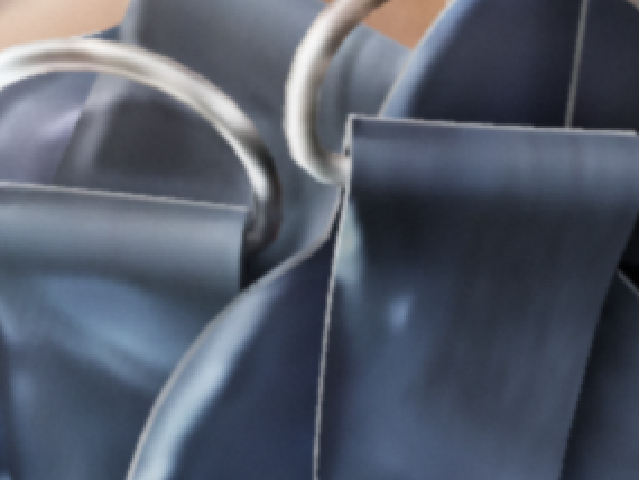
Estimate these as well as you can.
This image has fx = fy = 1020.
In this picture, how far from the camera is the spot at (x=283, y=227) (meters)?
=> 0.078 meters
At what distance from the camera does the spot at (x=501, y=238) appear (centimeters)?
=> 6.6 centimeters
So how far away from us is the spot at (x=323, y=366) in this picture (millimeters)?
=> 72 millimeters
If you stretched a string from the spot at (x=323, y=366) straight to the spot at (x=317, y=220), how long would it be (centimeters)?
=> 1.2 centimeters
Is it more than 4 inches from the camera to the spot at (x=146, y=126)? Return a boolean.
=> false
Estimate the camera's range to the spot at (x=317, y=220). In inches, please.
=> 3.0 inches
